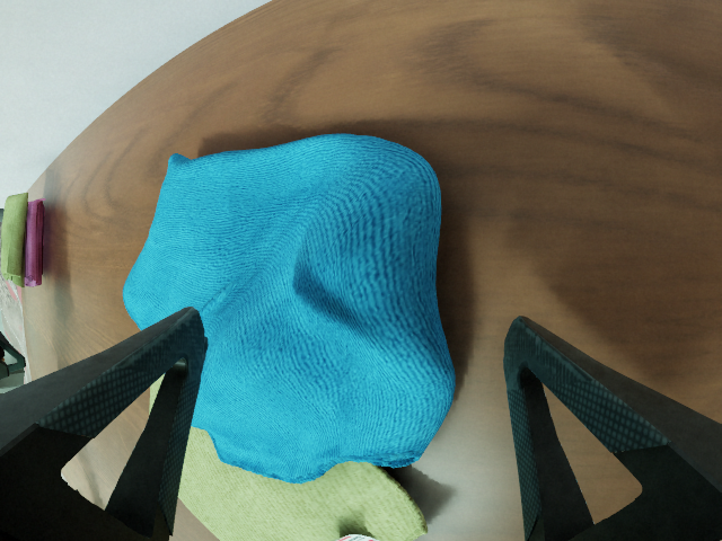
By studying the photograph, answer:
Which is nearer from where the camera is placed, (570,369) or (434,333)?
(570,369)

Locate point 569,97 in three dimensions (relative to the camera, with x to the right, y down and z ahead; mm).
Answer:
(83, -69, 109)

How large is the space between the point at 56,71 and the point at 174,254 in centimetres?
26.7

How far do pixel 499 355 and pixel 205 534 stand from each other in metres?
0.308

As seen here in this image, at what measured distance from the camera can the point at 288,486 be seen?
16.0cm

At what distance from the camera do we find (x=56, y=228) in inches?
15.76

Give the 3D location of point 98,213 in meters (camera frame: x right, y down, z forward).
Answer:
(-0.284, -0.062, 0.298)

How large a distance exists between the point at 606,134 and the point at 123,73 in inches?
14.99

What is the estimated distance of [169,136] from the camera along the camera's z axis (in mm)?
227

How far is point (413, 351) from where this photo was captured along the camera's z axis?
0.107 m

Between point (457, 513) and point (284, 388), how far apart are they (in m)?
0.104

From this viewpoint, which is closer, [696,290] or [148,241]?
[696,290]

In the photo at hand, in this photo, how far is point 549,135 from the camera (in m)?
0.114

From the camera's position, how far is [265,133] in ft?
0.587

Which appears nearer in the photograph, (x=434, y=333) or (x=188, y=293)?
(x=434, y=333)

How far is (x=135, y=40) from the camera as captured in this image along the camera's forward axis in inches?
7.77

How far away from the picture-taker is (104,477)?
0.365m
